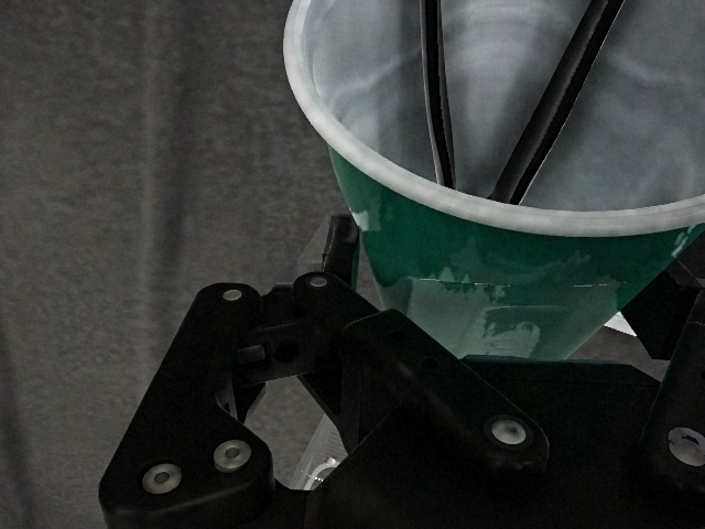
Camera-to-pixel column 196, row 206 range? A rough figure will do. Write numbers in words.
Twenty-six centimetres.
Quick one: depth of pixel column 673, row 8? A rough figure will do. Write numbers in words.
Thirteen centimetres.
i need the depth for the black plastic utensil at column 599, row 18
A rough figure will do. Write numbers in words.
Thirteen centimetres.
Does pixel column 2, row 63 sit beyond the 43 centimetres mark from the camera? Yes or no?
No.
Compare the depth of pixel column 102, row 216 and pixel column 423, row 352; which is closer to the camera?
Pixel column 423, row 352.
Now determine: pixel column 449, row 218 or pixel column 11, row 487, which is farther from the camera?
Pixel column 11, row 487.
